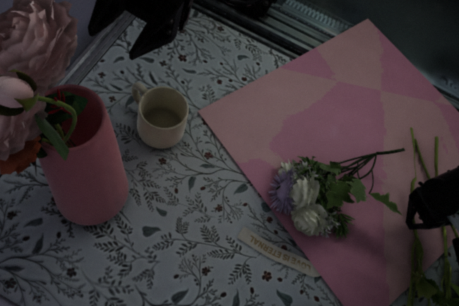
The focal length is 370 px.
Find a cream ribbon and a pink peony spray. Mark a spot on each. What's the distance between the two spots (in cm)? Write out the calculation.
Cream ribbon: at (258, 245), depth ~ 67.0 cm
Pink peony spray: at (0, 101), depth ~ 22.6 cm
Difference in the image plane ~ 31.4 cm
Depth difference = 67.0 - 22.6 = 44.4 cm
Straight-line distance = sqrt(difference in the image plane**2 + depth difference**2) = sqrt(31.4**2 + 44.4**2) = 54.4 cm
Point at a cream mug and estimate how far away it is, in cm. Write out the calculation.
Position in the image: (162, 109)
Opposite edges: (152, 146), (162, 86)
Apparent size = sqrt((162 - 152)**2 + (146 - 86)**2) = 61 px
Real size ~ 11.5 cm
Distance = focal length * real size / apparent size = 370 * 11.5 / 61 = 69.8 cm
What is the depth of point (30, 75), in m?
0.27
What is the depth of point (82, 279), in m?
0.61
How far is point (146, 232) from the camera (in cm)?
65.5
